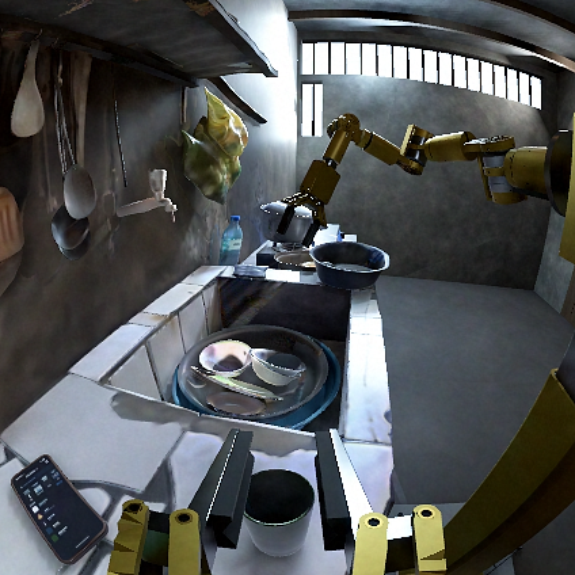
Query: Compare the depth of the rice paddle @ column 31, row 107 and the black smartphone @ column 48, row 497. Which is farther?
a: the black smartphone
b: the rice paddle
Result: b: the rice paddle
Query: If you measured from the camera, would the spot at pixel column 92, row 520 or the spot at pixel column 345, row 335 be closer?
a: the spot at pixel column 345, row 335
b: the spot at pixel column 92, row 520
Result: b: the spot at pixel column 92, row 520
Query: How much distance separates the camera from the spot at pixel column 52, row 259?
a: 68.9 cm
b: 44.9 cm
c: 105.8 cm
d: 29.2 cm
Result: b: 44.9 cm
Query: Tell me how much more distant the spot at pixel column 252, row 132 is than the spot at pixel column 259, row 303.
a: 46.6 cm
b: 99.8 cm
Result: a: 46.6 cm
Query: Is it the spot at pixel column 345, row 132 or the spot at pixel column 293, row 507 that's farther from the camera?
a: the spot at pixel column 345, row 132
b: the spot at pixel column 293, row 507
Result: a: the spot at pixel column 345, row 132
Query: Can you estimate how far the rice paddle @ column 31, row 107 is from the black smartphone @ column 48, row 497?
a: 37.3 cm
b: 56.9 cm
Result: b: 56.9 cm
Query: How far apart, point to point, are the spot at pixel column 92, row 520 and the spot at pixel column 252, row 132?
a: 320.2 cm
b: 164.3 cm
c: 623.7 cm
d: 1215.0 cm
Result: b: 164.3 cm
